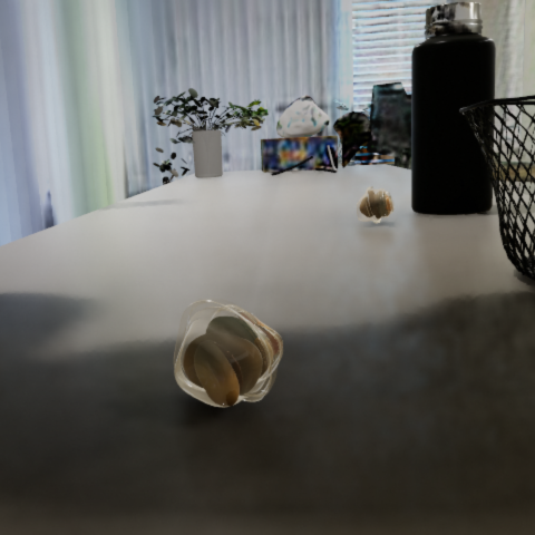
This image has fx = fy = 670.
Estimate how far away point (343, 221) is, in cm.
75.4
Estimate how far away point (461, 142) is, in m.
0.734
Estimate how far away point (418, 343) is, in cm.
29.9
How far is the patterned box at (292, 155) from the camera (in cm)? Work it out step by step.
True size ≈ 23.3 cm
Opposite edges: (261, 157), (337, 153)
Size in the image = sqrt((337 - 261)^2 + (157 - 153)^2) = 76 px
Depth = focal length * true size / size in the image = 670 * 23.3 / 76 = 205.4 cm
